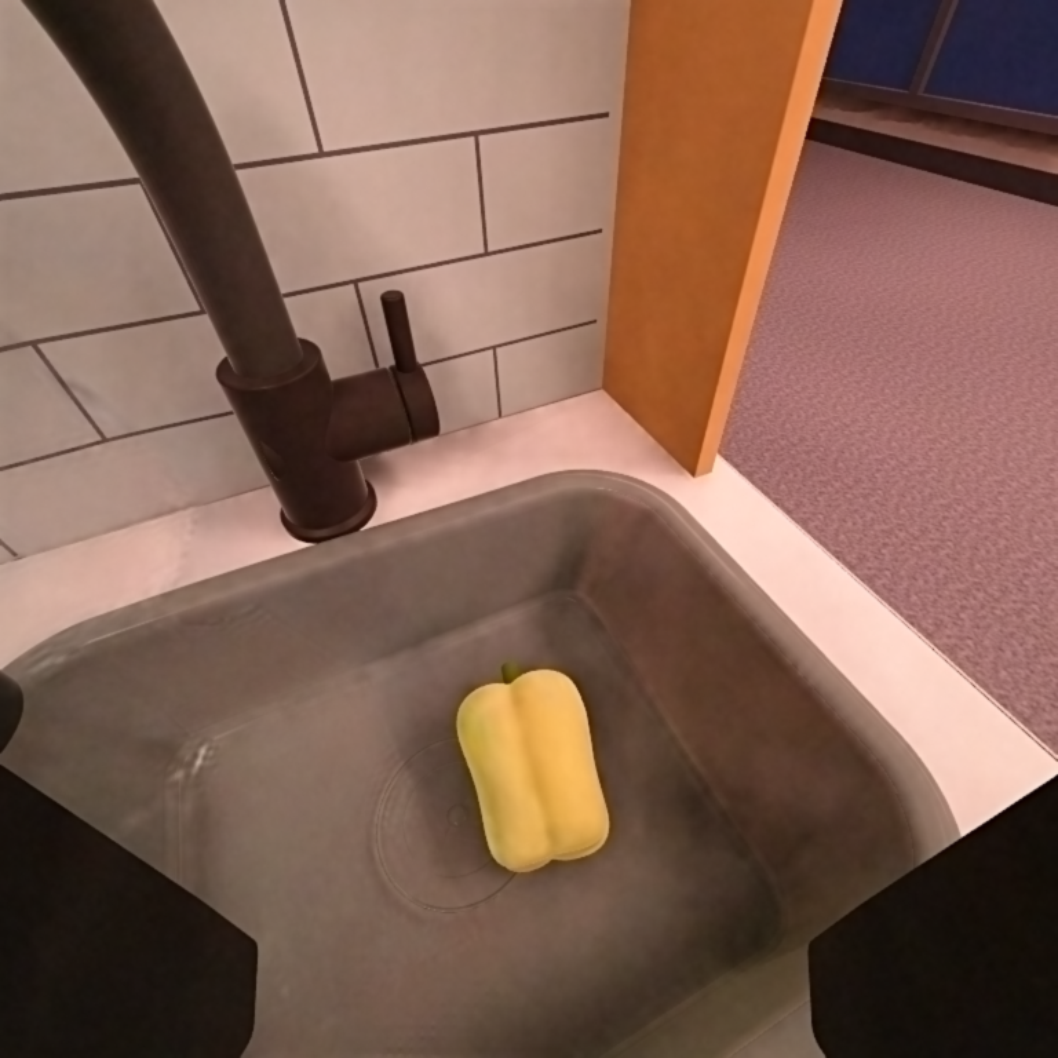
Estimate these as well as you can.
(1) Across, is the yellow bell pepper bigger than 2 inches?
a. No b. Yes
Solution: a.
(2) real length of the yellow bell pepper?
a. 2.7 inches b. 5.2 inches
Solution: a.
(3) I'd like to know the distance between the yellow bell pepper at pixel (522, 776) and the tap lever at pixel (423, 407).
a. 5.0 inches b. 3.5 inches
Solution: a.
